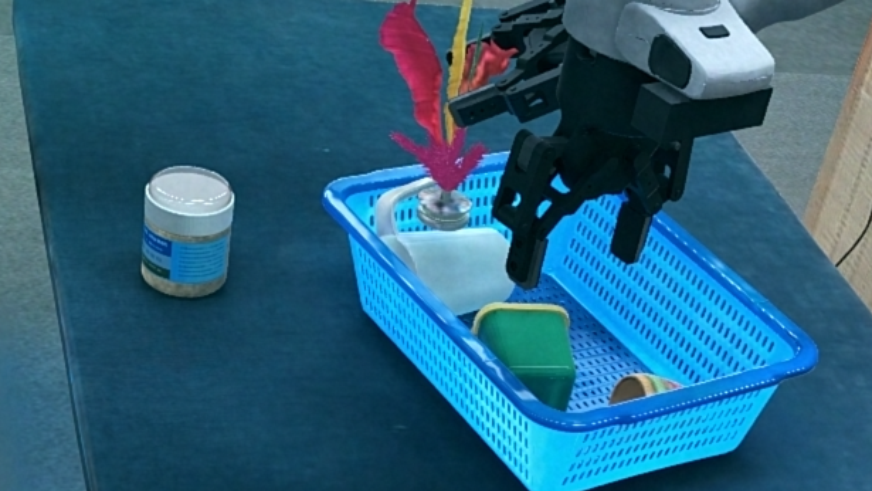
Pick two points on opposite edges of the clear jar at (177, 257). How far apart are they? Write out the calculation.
Actual size ~ 6.6 cm
Edges: (141, 254), (227, 262)
Apparent size = sqrt((227 - 141)**2 + (262 - 254)**2) = 86 px
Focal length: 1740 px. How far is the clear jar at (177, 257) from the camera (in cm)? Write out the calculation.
Depth = focal length * actual size / apparent size = 1740 * 6.6 / 86 = 133.5 cm
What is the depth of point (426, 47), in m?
1.235
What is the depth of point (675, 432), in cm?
130.2
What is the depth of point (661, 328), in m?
1.447
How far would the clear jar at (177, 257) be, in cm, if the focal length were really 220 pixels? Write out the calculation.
Depth = focal length * actual size / apparent size = 220 * 6.6 / 86 = 16.9 cm
